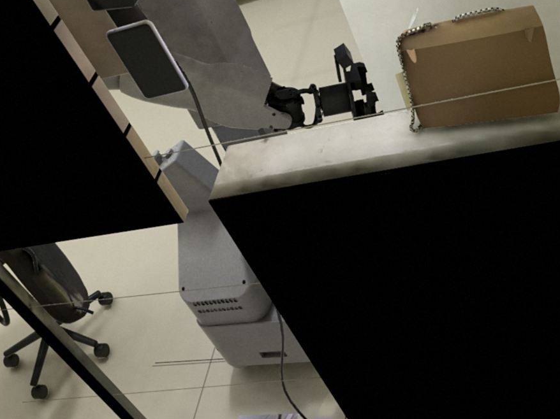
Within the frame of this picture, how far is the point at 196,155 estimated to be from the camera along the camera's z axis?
1.967m

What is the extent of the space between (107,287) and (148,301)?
226 mm

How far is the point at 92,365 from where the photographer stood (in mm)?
1796

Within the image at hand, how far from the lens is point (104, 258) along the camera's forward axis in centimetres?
287.1

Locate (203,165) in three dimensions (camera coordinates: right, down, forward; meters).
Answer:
(-0.201, -0.116, 1.973)

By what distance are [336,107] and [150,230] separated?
1.604m

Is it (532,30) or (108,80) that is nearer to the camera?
(532,30)

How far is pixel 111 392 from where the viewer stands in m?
1.849

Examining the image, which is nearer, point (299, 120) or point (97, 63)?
point (97, 63)

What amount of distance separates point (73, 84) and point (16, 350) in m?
1.693

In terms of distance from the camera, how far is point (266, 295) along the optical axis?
1996mm

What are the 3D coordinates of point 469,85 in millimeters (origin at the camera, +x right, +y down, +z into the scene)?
(263, -172, 1047)

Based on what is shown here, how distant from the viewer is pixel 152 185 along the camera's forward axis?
126.0 centimetres

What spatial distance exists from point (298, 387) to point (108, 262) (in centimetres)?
106.5

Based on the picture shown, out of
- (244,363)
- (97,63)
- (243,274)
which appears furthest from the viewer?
(244,363)

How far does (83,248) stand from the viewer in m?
2.971

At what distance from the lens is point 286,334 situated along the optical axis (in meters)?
1.994

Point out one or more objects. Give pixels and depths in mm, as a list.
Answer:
- black rounded rectangular slab (144,70): 1094 mm
